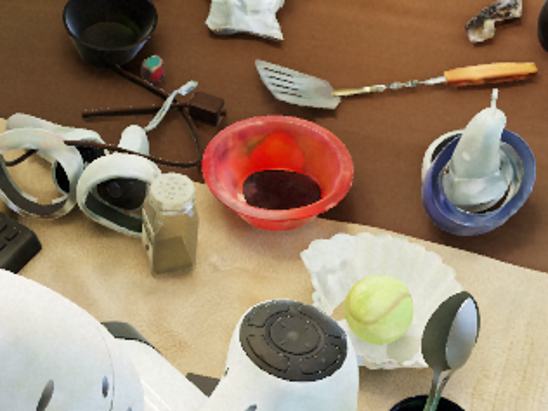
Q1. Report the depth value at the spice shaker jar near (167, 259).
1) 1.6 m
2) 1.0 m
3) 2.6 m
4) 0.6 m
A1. 1)

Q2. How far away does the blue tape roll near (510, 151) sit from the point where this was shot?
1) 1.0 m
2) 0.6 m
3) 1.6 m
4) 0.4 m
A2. 3)

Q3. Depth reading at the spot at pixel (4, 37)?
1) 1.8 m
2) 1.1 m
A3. 1)

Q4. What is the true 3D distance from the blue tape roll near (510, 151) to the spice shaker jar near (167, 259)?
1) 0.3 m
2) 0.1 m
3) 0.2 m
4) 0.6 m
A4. 1)

